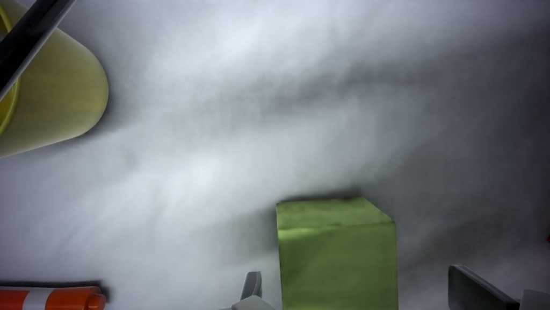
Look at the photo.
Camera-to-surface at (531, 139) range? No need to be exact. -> 20 cm
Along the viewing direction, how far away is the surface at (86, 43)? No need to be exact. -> 19 cm
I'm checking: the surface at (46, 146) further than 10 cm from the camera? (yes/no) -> yes
